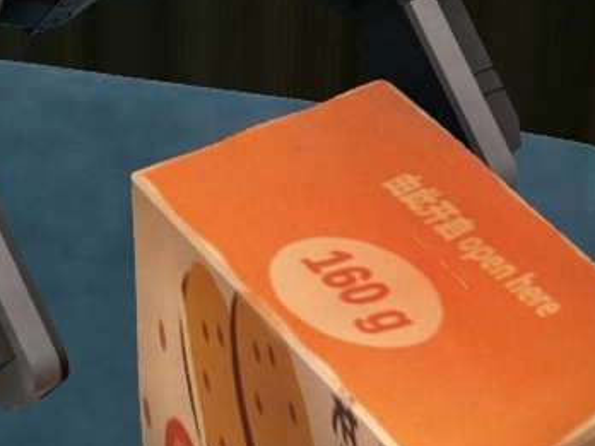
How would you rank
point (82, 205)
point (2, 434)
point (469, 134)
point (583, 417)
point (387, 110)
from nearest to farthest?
point (583, 417)
point (387, 110)
point (469, 134)
point (2, 434)
point (82, 205)

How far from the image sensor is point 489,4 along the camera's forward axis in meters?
1.690

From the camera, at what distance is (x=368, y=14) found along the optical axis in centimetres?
56.9

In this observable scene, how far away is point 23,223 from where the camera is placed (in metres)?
0.847

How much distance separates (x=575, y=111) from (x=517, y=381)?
1.281 metres

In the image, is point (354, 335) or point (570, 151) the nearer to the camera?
point (354, 335)

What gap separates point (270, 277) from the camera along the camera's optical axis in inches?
19.13

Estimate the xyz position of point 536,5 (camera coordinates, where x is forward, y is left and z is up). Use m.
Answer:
(1.694, -0.128, 0.116)

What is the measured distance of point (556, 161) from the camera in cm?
87.2

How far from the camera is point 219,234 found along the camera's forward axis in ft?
1.616

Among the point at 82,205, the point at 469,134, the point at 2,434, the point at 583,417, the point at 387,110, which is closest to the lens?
the point at 583,417

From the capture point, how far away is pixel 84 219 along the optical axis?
2.786ft

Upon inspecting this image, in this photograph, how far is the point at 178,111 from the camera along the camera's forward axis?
0.886 meters

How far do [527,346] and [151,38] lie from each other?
121.8 centimetres

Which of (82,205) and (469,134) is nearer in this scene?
(469,134)

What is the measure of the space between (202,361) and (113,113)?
385mm

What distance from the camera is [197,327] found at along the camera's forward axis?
19.77 inches

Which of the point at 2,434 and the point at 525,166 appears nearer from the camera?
the point at 2,434

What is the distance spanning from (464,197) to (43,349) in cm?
7.3

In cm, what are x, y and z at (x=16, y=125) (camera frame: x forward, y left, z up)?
(88.0, 7.8, 2.7)

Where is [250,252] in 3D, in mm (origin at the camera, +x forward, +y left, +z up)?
(490, 7, -5)

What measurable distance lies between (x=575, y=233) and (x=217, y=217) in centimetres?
36.4

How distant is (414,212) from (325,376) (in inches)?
1.52
